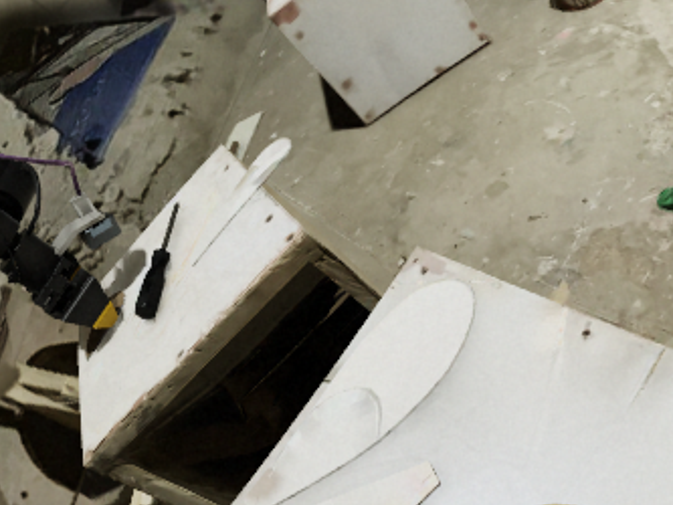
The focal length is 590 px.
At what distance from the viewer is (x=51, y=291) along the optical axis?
0.571 m

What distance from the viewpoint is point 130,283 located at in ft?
2.207

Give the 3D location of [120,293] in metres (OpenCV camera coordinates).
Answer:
(-0.258, 0.048, 0.669)

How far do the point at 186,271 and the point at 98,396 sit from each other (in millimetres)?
163

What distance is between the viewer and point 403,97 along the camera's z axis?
113.2 cm

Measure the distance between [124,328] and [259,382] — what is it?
1.057ft

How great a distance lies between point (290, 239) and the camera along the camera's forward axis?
0.498 meters

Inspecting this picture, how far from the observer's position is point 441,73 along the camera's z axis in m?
1.102

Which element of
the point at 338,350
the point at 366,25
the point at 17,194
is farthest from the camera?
the point at 366,25

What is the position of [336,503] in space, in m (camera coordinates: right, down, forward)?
(0.002, 0.132, 0.289)

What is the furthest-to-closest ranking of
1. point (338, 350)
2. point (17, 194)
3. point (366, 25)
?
1. point (366, 25)
2. point (338, 350)
3. point (17, 194)

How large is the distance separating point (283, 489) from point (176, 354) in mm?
227

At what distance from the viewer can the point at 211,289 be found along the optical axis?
535 millimetres

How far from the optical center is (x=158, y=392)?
19.57 inches

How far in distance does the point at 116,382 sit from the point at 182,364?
110mm

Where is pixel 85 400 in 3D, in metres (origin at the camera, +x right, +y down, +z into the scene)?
(-0.267, 0.158, 0.574)

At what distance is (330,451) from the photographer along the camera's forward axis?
314 mm

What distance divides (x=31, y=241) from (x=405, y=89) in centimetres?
77.7

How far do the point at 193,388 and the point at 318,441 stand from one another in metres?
0.520

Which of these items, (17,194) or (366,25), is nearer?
(17,194)

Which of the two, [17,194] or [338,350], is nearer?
[17,194]

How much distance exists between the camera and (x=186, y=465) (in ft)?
2.040
